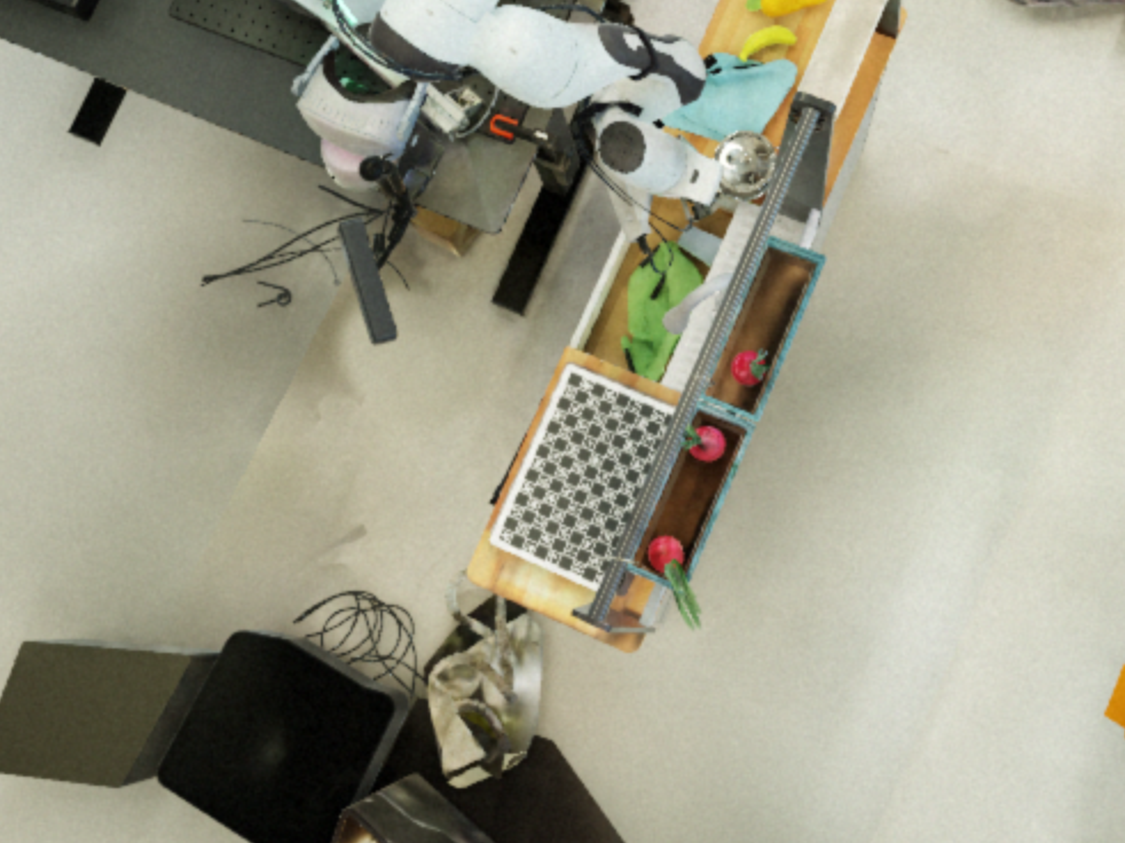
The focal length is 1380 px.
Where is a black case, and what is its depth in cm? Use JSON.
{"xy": [308, 734], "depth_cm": 252.1}
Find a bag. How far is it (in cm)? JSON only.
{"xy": [502, 713], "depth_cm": 261.1}
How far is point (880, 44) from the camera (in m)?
2.225
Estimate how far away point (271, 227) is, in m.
2.898
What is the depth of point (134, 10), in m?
2.243
